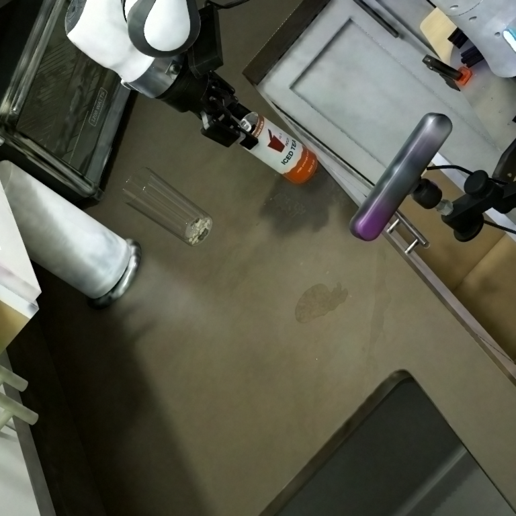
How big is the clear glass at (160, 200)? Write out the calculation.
Actual size ≈ 17.1 cm
Edge pixels: (128, 179), (209, 233)
Apparent size = √((209 - 128)² + (233 - 179)²) = 97 px
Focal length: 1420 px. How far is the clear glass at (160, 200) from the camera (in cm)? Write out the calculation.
Depth = focal length × actual size / apparent size = 1420 × 17.1 / 97 = 250.3 cm
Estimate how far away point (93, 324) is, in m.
2.63
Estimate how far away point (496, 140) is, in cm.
218.7
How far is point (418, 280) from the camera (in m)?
1.98
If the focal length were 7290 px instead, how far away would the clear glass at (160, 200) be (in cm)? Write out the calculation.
Depth = focal length × actual size / apparent size = 7290 × 17.1 / 97 = 1285.1 cm
